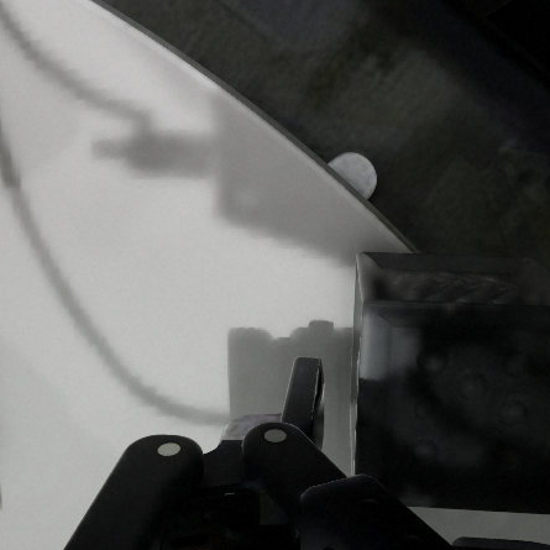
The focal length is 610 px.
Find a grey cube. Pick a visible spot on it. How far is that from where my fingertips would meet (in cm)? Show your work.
Where the fingertips would meet: at (459, 381), depth ≈ 16.5 cm
Grey cube: at (476, 377), depth ≈ 14.5 cm
Forward = object depth - fingertip depth = 14.5 - 16.5 = -2.0 cm
Right of the fingertips ≈ -0.1 cm
Down from the fingertips ≈ -0.5 cm
Distance = √(forward² + right² + down²) = √((-2.0)² + (-0.1)² + (-0.5)²) = 2.1 cm
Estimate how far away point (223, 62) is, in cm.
89.5
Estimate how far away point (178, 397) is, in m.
0.208
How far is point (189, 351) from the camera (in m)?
0.204
